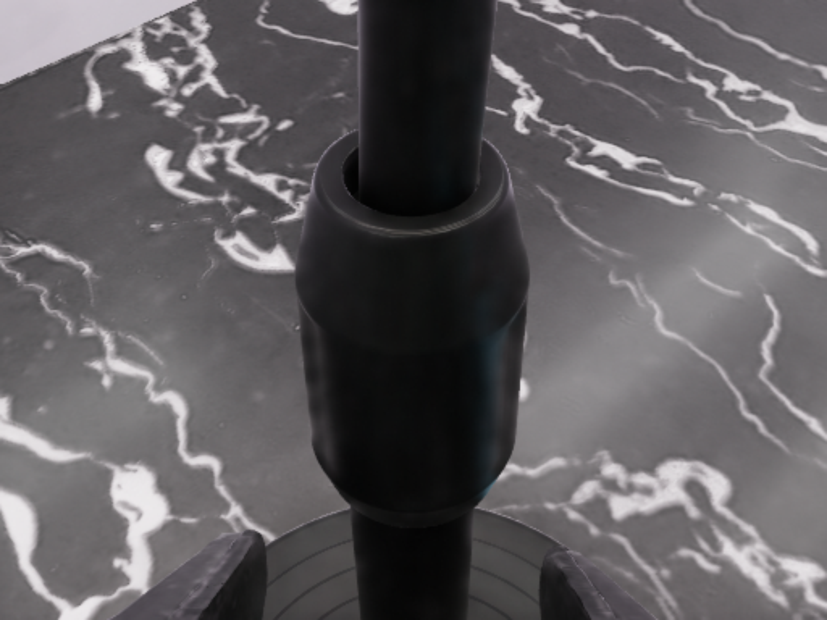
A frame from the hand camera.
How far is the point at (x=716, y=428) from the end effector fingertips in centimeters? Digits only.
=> 14.2
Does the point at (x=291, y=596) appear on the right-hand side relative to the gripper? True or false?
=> False
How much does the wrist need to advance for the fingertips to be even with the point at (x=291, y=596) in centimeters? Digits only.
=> 2.8
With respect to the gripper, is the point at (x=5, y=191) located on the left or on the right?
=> left
